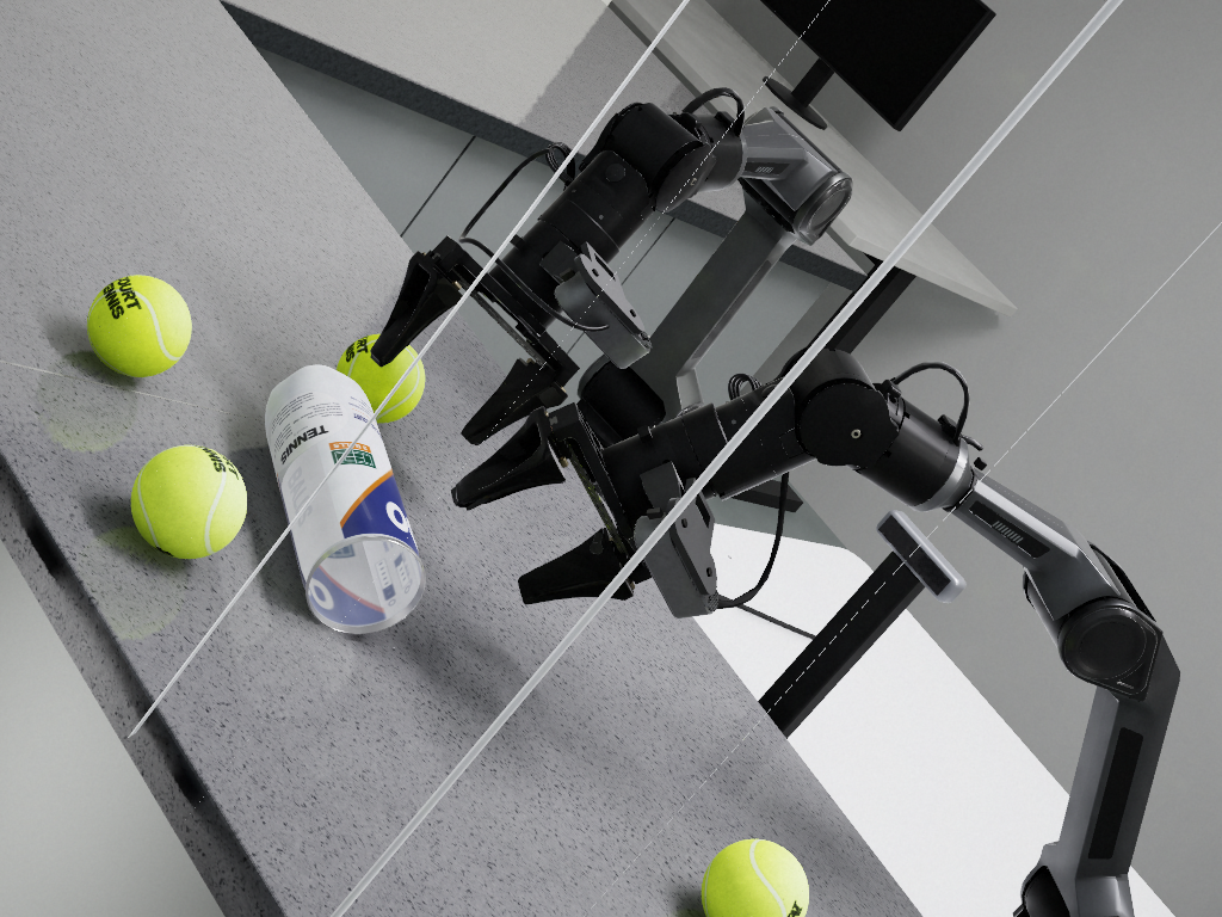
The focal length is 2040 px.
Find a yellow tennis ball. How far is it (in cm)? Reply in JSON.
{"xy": [207, 502], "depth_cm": 117.6}
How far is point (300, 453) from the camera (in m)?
1.319
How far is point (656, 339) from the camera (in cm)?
180.2
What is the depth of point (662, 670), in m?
1.541
